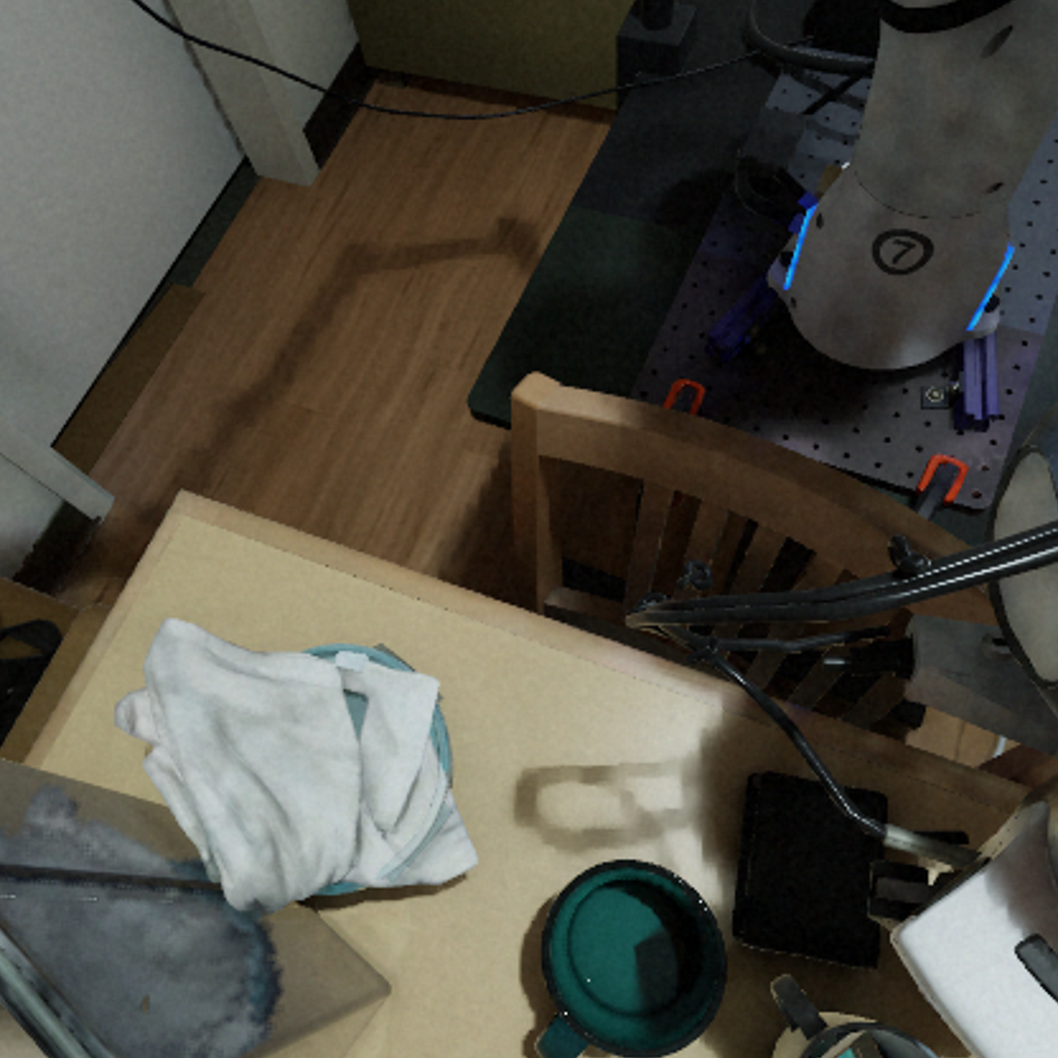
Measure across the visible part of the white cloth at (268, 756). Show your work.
True size ≈ 17.1 cm
Endpoints: (150, 778), (429, 728)
Size in pixels = √((429 - 150)² + (778 - 728)²) = 283 px
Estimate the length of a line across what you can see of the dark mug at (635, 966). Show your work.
True size ≈ 10.3 cm
Endpoints: (541, 966), (727, 966)
Size in pixels = 727 - 541 = 186 px
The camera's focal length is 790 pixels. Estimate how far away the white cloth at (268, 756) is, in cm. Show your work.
Distance from the camera = focal length × true size / size in pixels = 790 × 17.1 / 283 = 47.7 cm
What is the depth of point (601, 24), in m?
1.589
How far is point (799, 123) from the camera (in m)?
0.767
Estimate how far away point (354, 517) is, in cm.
156.9
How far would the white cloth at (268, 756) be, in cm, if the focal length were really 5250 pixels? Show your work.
Distance from the camera = focal length × true size / size in pixels = 5250 × 17.1 / 283 = 317.2 cm
